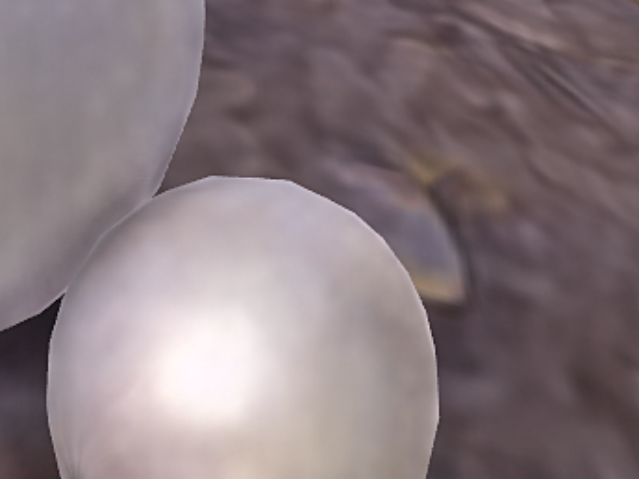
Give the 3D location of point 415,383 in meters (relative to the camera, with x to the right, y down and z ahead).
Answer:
(0.013, 0.019, 0.111)

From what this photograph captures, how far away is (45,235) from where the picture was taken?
11.3cm

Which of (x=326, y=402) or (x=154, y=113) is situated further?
(x=154, y=113)

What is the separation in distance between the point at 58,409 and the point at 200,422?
2.5 cm

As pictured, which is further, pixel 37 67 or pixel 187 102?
pixel 187 102

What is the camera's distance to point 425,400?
11.2 cm

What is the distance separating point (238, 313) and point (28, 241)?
0.032 m

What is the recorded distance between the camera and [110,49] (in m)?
0.110

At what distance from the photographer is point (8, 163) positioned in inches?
4.03

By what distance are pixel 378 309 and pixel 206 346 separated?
24 millimetres

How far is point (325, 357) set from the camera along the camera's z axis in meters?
0.102

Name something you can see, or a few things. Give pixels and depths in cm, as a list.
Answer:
- whitish round vegetable (275, 463): 9.8 cm

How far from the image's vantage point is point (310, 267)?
0.107 meters

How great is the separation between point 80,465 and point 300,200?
47 mm

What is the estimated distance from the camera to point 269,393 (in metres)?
0.099

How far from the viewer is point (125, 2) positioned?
0.363 feet

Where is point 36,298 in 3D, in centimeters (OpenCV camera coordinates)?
(-4.4, 0.9, 12.5)
